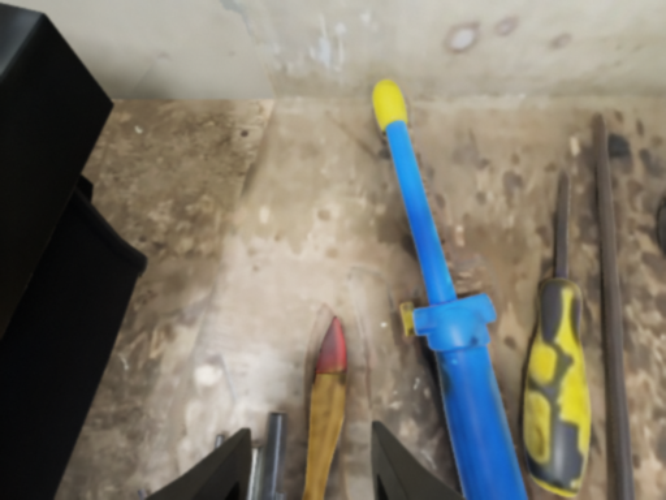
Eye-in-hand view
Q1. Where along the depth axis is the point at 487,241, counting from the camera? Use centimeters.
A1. Approximately 20.1 cm.

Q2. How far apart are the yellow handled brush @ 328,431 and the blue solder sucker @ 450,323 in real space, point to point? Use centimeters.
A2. roughly 7.8 cm

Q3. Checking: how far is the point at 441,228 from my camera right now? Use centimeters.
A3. I'd say 20.4 cm.

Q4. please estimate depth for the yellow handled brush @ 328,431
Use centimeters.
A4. 16.1 cm.

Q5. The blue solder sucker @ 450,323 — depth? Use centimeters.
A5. The blue solder sucker @ 450,323 sits about 16.0 cm away.

